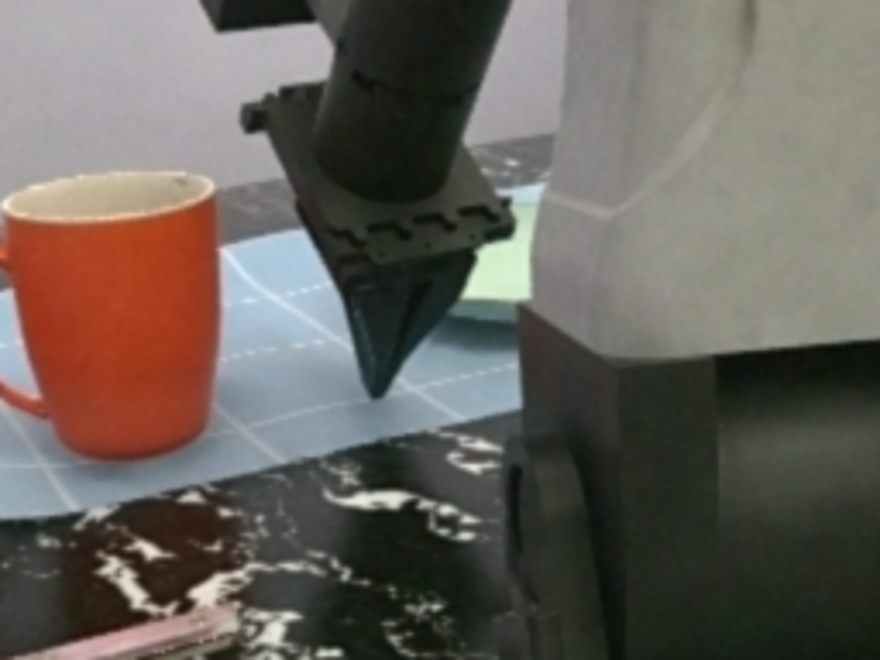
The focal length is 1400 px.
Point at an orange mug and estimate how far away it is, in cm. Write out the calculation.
Pixel: (111, 393)
Edges: (70, 178), (70, 452)
Span in pixels = 452 - 178 = 274 px
True span ≈ 11.4 cm
Depth = focal length × true span / span in pixels = 1400 × 11.4 / 274 = 58.2 cm
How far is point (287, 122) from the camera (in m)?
0.557
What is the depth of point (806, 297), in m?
0.209
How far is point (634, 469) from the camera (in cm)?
20.7
